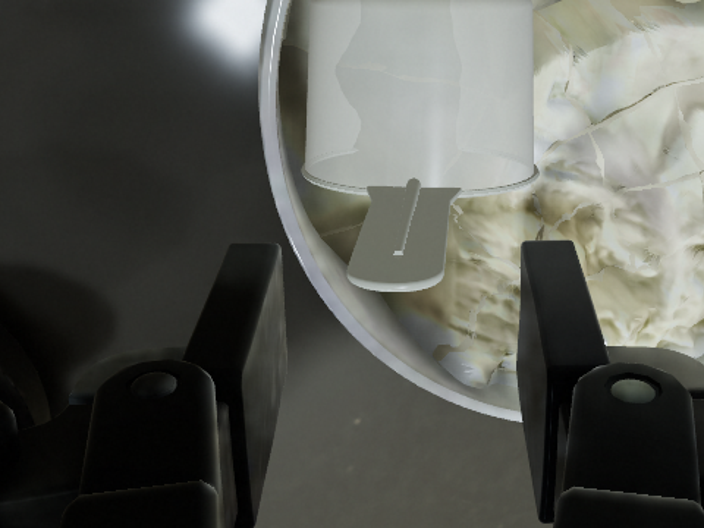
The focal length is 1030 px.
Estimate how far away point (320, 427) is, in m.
0.316
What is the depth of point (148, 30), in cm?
26.0
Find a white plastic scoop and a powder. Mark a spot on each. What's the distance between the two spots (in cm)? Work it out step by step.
White plastic scoop: pixel (426, 125), depth ≈ 19.0 cm
Powder: pixel (568, 170), depth ≈ 25.3 cm
Offset across the image ≈ 3.5 cm
Depth offset = 25.3 - 19.0 = 6.3 cm
Distance = √(offset across the image² + depth offset²) = √(3.5² + 6.3²) = 7.2 cm
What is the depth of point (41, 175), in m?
0.268
